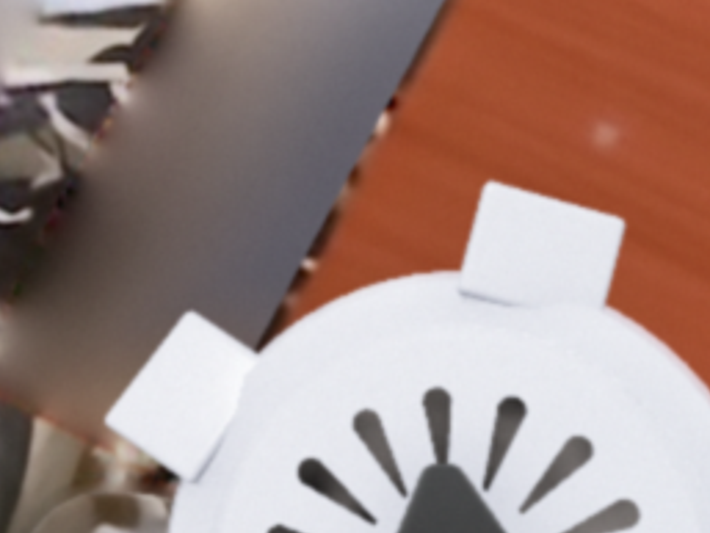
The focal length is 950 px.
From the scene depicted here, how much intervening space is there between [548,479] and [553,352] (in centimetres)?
1.8

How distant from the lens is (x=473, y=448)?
13.0 centimetres

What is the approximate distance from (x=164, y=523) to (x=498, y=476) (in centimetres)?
32.3

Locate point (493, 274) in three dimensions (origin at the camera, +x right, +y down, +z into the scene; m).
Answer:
(0.020, 0.002, 0.139)

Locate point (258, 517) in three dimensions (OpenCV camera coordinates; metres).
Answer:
(-0.014, 0.036, 0.133)

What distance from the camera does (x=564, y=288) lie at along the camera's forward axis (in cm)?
13.9

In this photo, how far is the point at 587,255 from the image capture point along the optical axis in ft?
0.458

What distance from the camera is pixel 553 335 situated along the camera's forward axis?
0.446 feet

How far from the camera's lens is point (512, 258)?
5.48 inches

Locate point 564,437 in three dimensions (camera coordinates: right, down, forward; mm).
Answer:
(29, 24, 128)

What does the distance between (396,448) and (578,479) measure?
26 millimetres

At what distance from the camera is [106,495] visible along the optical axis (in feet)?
1.405

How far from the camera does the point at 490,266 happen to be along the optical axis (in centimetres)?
13.9

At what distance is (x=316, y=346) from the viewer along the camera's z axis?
14.3 centimetres

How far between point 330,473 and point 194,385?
0.027 metres

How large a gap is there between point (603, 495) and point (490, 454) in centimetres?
1.6

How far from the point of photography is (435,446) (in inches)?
5.14

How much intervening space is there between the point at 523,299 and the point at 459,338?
12 mm
